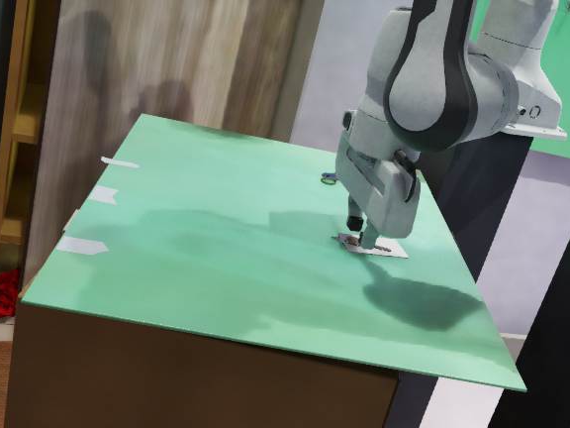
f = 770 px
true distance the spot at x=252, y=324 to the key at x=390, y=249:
0.301 m.
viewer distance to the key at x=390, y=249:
1.013 m.
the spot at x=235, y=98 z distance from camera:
1.702 m.
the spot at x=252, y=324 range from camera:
0.773 m.
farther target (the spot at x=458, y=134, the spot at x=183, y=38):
The spot at x=183, y=38.
